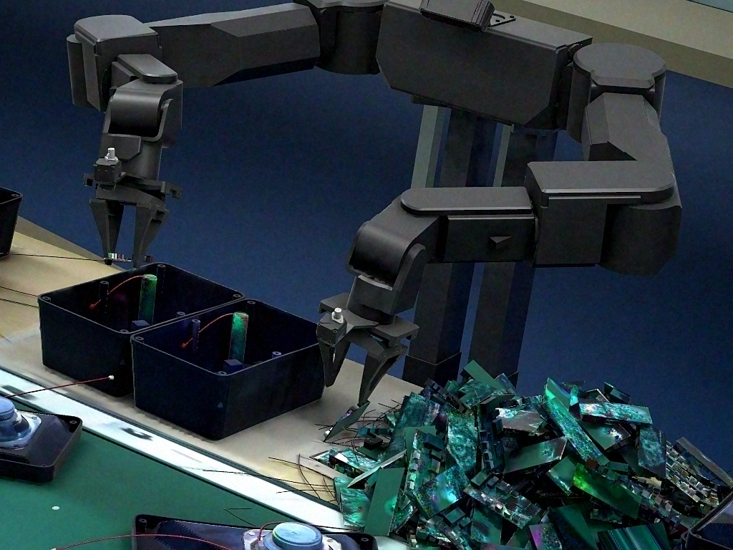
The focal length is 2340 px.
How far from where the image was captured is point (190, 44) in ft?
10.108

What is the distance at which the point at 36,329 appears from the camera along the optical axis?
2.872 m

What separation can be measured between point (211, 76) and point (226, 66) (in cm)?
2.5

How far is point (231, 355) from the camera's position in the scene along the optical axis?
278.4 centimetres

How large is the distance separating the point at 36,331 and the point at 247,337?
260mm

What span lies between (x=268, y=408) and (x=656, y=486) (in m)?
0.453

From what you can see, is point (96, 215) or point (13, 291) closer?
point (96, 215)

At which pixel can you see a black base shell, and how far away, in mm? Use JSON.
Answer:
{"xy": [234, 388], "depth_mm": 2612}

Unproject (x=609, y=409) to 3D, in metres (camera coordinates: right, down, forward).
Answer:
(0.260, 0.144, 2.508)

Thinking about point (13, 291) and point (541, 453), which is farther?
point (13, 291)

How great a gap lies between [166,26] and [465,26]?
1.296ft

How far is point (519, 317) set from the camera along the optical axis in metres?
3.322

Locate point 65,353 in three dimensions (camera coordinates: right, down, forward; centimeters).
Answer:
(-35.0, 9.1, 272.6)

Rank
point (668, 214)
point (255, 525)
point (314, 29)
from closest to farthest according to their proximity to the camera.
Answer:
point (255, 525) < point (668, 214) < point (314, 29)

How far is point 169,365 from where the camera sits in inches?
103.39

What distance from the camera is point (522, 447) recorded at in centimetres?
249.3

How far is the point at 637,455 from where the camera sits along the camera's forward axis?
99.61 inches

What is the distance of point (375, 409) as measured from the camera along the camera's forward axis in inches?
109.68

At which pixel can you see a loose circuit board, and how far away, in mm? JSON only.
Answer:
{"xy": [422, 527], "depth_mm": 2436}
